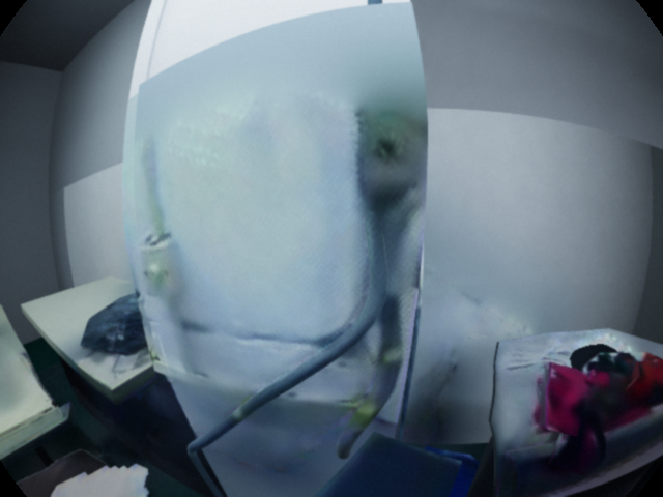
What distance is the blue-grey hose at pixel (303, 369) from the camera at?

11.1 in

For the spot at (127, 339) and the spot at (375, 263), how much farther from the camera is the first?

14.5 in

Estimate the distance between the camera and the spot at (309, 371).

11.0 in

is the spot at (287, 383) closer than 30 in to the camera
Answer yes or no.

yes

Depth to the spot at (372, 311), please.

10.2 in

